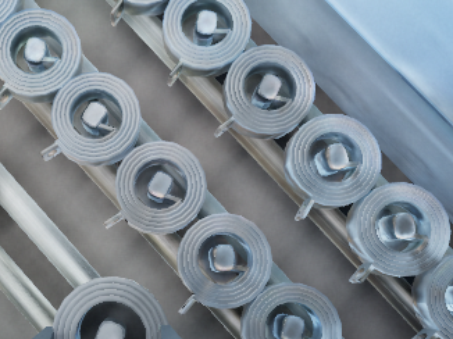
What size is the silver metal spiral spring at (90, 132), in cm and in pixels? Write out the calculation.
Actual span ~ 2.2 cm
Opposite edges: (86, 166), (100, 72)
Apparent span = sqrt((100 - 86)**2 + (166 - 72)**2) = 95 px
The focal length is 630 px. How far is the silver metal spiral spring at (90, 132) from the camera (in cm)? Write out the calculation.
Distance = focal length * actual span / apparent span = 630 * 2.2 / 95 = 14.6 cm
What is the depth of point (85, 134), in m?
0.153
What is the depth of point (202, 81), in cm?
15.4
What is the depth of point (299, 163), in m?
0.144
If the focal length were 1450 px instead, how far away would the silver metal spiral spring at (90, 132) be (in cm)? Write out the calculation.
Distance = focal length * actual span / apparent span = 1450 * 2.2 / 95 = 33.6 cm
